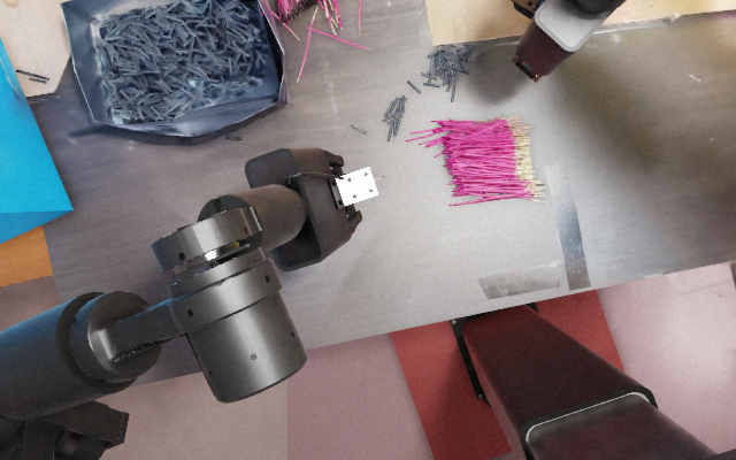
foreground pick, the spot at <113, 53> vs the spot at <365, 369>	spot at <113, 53>
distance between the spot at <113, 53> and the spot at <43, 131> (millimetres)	133
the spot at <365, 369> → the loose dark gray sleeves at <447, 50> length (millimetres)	942
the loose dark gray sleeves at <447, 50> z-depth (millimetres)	750
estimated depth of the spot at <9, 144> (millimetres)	709
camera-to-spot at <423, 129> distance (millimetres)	759
